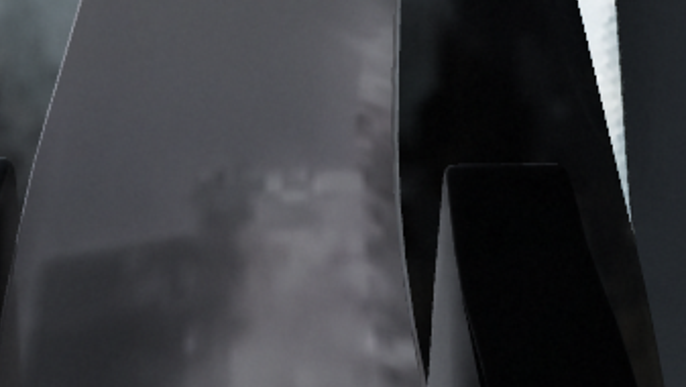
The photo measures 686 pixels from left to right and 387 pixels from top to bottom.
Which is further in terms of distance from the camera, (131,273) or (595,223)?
(595,223)

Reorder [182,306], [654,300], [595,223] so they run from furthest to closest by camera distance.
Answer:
[654,300], [595,223], [182,306]

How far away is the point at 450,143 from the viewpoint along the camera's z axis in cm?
16.2

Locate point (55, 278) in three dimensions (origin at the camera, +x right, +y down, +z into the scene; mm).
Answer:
(-16, 5, 85)

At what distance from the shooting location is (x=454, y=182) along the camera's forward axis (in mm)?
91

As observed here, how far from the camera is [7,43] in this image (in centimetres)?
19.4

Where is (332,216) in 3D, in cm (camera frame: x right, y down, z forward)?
(-0.1, 0.1, 8.9)

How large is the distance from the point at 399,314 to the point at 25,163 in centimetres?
8.5

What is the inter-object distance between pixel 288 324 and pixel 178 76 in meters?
0.019

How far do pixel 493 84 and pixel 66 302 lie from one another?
9.9 cm

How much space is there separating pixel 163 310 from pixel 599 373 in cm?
2.4

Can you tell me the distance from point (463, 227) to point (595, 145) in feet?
0.349

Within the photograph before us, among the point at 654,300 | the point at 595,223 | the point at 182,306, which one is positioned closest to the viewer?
the point at 182,306

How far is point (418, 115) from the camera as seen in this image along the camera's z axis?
163mm

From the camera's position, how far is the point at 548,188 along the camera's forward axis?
9.1cm

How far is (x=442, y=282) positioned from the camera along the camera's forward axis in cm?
9.3

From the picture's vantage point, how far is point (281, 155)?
3.59 inches

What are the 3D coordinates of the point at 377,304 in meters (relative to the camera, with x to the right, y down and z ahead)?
(0.002, 0.006, 0.086)

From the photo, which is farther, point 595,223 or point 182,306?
point 595,223

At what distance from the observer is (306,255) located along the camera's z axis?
87 millimetres

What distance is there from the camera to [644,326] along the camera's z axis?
6.69 inches
